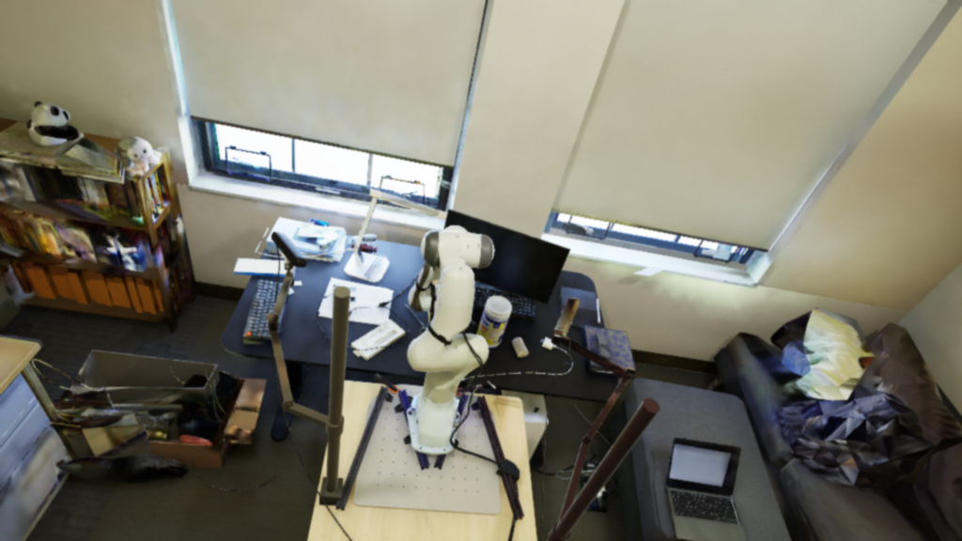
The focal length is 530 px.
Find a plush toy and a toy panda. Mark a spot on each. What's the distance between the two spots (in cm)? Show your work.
Plush toy: at (139, 156), depth ≈ 225.6 cm
Toy panda: at (50, 120), depth ≈ 214.2 cm
Difference across the image ≈ 31.3 cm
Depth difference = 225.6 - 214.2 = 11.4 cm
Total distance = √(difference across the image² + depth difference²) = √(31.3² + 11.4²) = 33.3 cm
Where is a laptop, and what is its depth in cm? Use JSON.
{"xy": [717, 514], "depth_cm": 218.8}
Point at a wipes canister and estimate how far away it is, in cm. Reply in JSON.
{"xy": [500, 309], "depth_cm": 212.2}
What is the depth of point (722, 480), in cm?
226.4
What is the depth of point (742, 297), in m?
2.982
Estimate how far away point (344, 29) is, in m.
2.145
